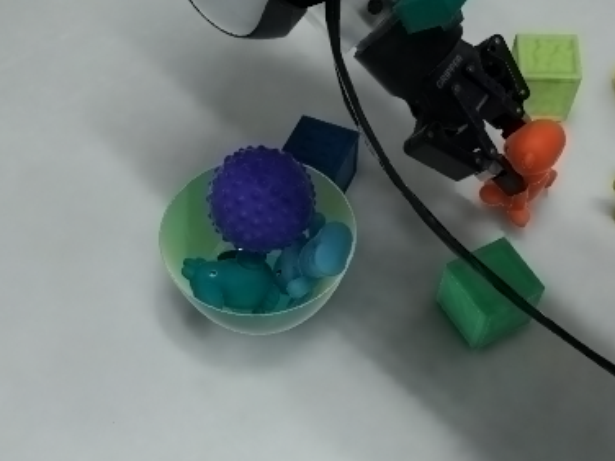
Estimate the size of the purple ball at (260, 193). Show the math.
True size: about 8.3 cm
Edges: (260, 145), (260, 255)
Apparent size = 255 - 145 = 110 px
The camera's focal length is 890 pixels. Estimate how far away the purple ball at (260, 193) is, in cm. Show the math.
Depth = focal length * true size / apparent size = 890 * 8.3 / 110 = 67.2 cm
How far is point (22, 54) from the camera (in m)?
0.928
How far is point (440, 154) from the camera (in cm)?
68.5
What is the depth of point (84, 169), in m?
0.841
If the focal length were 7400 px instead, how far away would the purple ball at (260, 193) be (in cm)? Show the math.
Depth = focal length * true size / apparent size = 7400 * 8.3 / 110 = 558.4 cm
